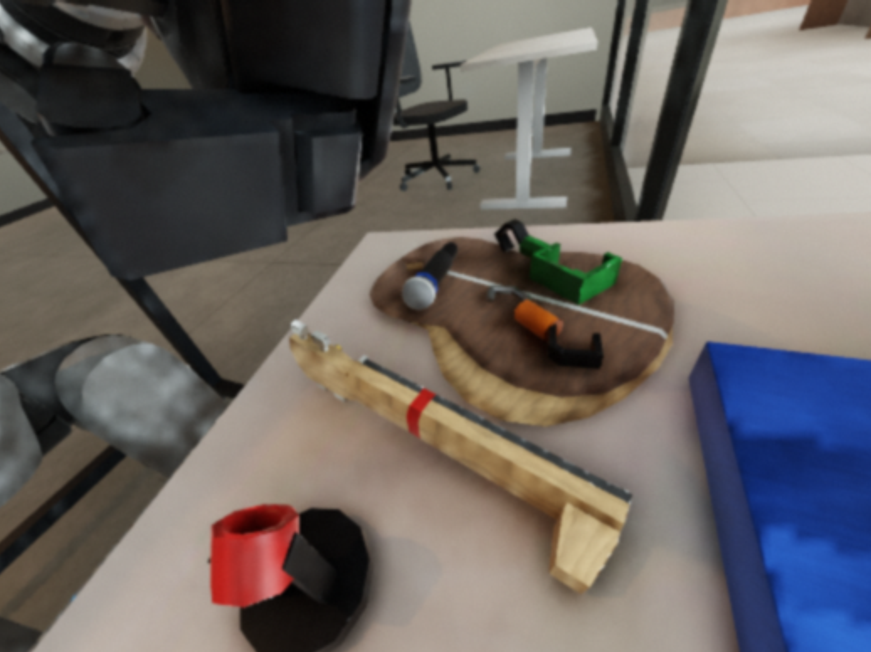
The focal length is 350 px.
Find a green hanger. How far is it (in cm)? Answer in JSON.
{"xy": [606, 278], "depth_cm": 20.4}
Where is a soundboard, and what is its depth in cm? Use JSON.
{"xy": [535, 404], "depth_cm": 16.1}
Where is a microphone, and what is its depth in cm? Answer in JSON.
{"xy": [421, 294], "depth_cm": 21.1}
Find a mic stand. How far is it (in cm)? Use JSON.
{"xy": [325, 580], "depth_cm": 11.1}
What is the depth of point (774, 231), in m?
0.243
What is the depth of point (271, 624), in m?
0.111
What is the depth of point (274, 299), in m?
1.743
